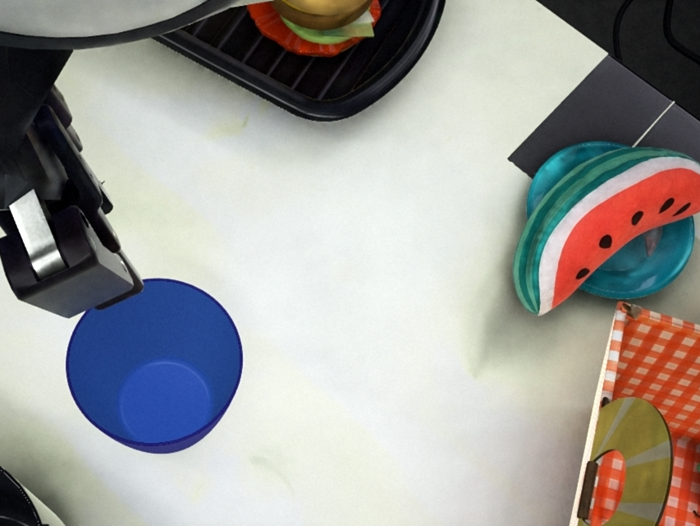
Question: the depth at pixel (655, 191)? Reply in plain English.
Answer: Pixel (655, 191) has a depth from the camera of 0.54 metres.

Question: The watermelon plushie near (599, 187): more than 0.26 metres from the lens or not?
Answer: yes

Question: Is the blue cup near (164, 339) at less than 0.9 metres from the camera?
Answer: yes

Question: pixel (95, 491) vs pixel (64, 238), which is further away
Reply in plain English.
Answer: Comparing pixel (95, 491) with pixel (64, 238), the object at greater depth is pixel (95, 491).

Question: In this picture, how far from the camera is pixel (100, 146)? Reply in plain English.
Answer: The estimated depth of pixel (100, 146) from the camera is 0.58 metres.

Question: how about pixel (112, 447), is it farther than 0.7 metres from the camera
Answer: no

